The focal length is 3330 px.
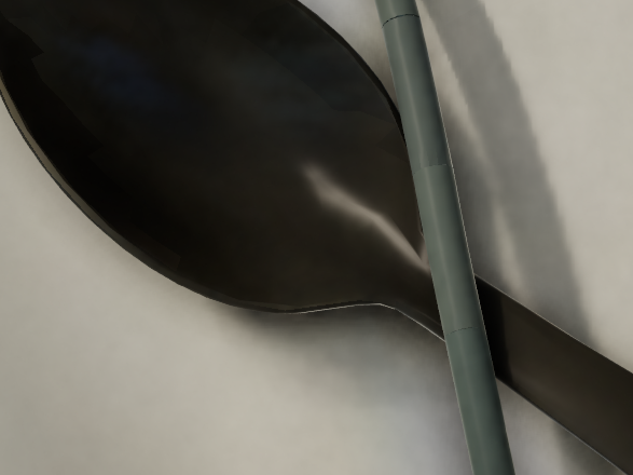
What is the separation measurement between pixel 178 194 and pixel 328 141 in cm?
3.4

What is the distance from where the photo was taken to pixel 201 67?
0.71m

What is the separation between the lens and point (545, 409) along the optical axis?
2.229 feet

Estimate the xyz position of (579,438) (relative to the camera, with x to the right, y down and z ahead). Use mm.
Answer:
(54, 41, 678)

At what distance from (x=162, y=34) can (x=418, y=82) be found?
0.06 meters

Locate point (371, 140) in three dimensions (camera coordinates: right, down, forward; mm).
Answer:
(12, -20, 702)

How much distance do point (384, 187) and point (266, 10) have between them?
45mm

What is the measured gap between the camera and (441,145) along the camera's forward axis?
0.69 m

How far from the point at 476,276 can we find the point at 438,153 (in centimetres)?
2.7

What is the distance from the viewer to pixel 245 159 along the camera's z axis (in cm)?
71.2

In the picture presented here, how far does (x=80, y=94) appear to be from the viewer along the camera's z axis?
2.303ft

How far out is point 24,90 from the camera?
688mm

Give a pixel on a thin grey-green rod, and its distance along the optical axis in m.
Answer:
(454, 315), 0.679 m

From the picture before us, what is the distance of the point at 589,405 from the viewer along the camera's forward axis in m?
0.68

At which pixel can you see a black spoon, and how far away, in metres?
(285, 179), 0.710 metres

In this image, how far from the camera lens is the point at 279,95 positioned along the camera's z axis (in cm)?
71.0
